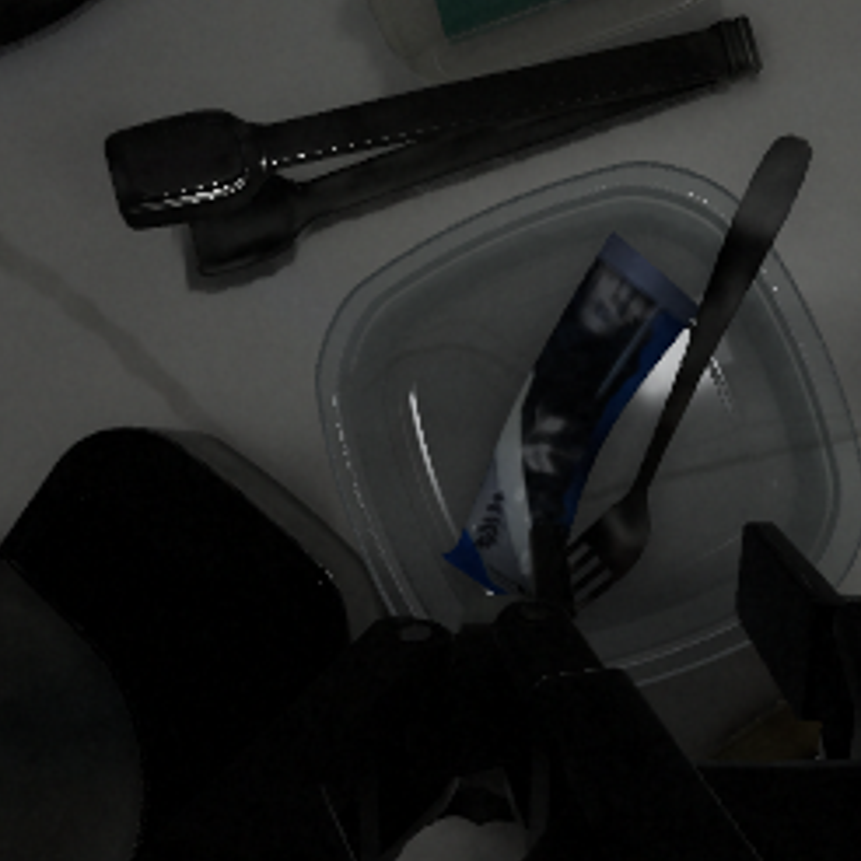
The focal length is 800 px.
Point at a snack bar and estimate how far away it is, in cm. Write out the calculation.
Location: (589, 369)
Endpoints: (477, 580), (654, 270)
Size in the image = sqrt((654 - 477)**2 + (580 - 270)**2) = 357 px
Actual size ~ 13.3 cm
Depth = focal length * actual size / size in the image = 800 * 13.3 / 357 = 29.8 cm
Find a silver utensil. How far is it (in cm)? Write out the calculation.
Location: (201, 183)
Endpoints: (121, 213), (758, 54)
Size in the image = sqrt((758 - 121)**2 + (213 - 54)**2) = 657 px
Actual size ~ 23.8 cm
Depth = focal length * actual size / size in the image = 800 * 23.8 / 657 = 29.0 cm
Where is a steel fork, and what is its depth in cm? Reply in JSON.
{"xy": [782, 176], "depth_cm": 24.6}
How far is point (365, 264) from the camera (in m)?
0.34
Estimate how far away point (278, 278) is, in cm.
34.2
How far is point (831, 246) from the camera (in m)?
0.30
